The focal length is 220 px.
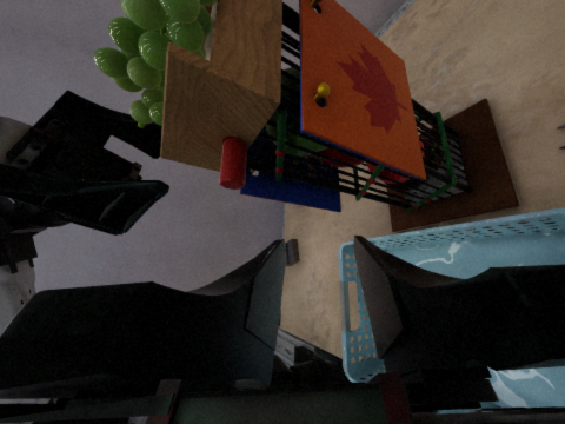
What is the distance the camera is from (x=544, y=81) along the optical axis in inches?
8.34

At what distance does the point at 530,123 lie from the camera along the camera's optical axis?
0.718 feet

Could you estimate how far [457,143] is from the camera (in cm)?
27.9

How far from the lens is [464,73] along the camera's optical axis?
29.6 cm

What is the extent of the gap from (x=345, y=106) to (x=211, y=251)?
2.191 ft

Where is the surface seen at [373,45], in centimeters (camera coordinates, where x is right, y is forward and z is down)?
(8.9, 19.3, -15.5)

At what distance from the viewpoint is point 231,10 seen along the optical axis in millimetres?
132

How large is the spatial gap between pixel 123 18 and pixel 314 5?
0.123 m

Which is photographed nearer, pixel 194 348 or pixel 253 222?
pixel 194 348

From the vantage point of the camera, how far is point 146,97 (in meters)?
0.190

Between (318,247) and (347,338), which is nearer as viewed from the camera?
(347,338)

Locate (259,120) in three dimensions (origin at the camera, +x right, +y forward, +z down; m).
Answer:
(-0.011, 0.146, -0.059)

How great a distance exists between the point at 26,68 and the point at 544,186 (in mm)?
1045

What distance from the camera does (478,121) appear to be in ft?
0.857

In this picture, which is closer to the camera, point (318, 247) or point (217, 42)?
point (217, 42)

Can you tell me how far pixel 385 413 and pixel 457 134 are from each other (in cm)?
37.9

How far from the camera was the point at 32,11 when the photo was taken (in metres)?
0.604
